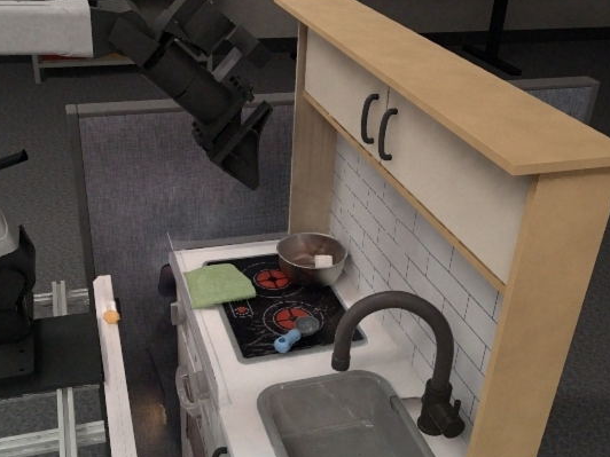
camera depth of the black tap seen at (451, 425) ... 0.844 metres
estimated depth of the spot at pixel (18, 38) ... 0.782 metres
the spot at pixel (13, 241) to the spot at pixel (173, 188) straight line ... 0.426 metres
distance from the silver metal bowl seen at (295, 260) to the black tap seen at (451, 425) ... 0.463 metres
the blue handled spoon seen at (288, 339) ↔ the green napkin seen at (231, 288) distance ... 0.166 metres
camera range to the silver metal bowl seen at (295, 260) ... 1.227 metres
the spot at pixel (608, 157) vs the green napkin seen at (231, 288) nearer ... The spot at pixel (608, 157)
